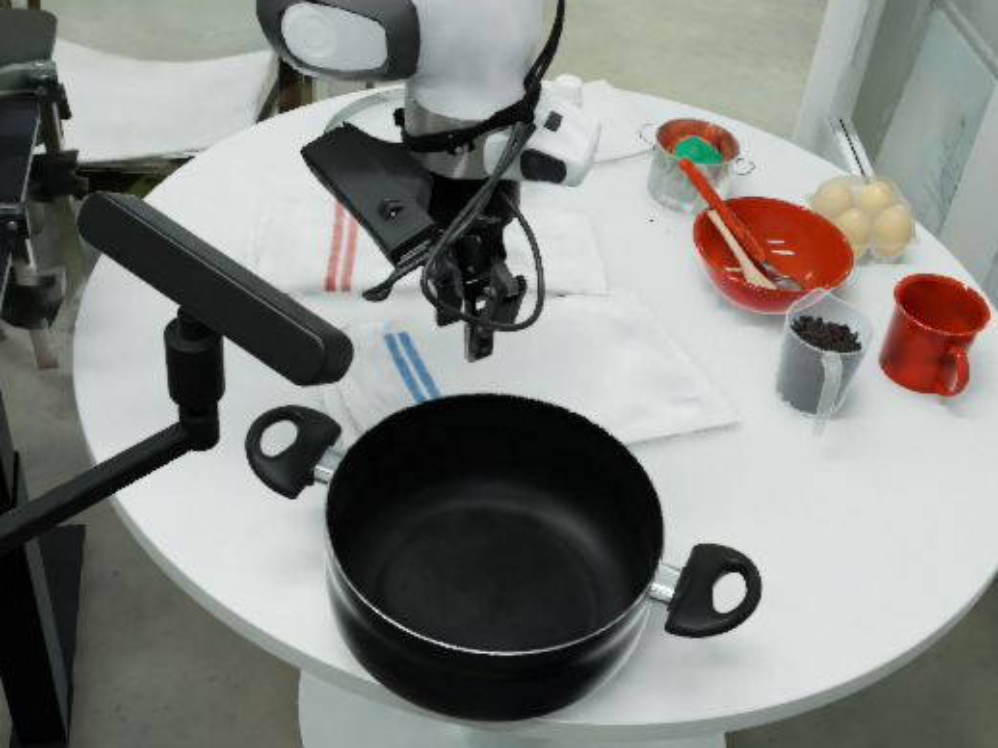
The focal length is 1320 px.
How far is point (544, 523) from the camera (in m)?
1.058
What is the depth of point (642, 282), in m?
1.329
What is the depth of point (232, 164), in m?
1.408
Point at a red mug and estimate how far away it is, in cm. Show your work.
Pixel: (948, 319)
Endpoints: (920, 392), (948, 277)
Apparent span = √((948 - 920)² + (392 - 277)²) = 118 px
Actual span ≈ 11.4 cm
Distance = focal length · actual span / apparent span = 1320 · 11.4 / 118 = 127.5 cm
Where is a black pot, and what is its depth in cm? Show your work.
Pixel: (463, 496)
Endpoints: (329, 605), (633, 453)
Apparent span = √((633 - 329)² + (605 - 453)²) = 340 px
Actual span ≈ 25.3 cm
Distance = focal length · actual span / apparent span = 1320 · 25.3 / 340 = 98.2 cm
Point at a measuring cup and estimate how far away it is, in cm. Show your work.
Pixel: (819, 380)
Endpoints: (789, 408), (841, 300)
Apparent span = √((841 - 789)² + (408 - 300)²) = 120 px
Actual span ≈ 10.9 cm
Distance = focal length · actual span / apparent span = 1320 · 10.9 / 120 = 119.9 cm
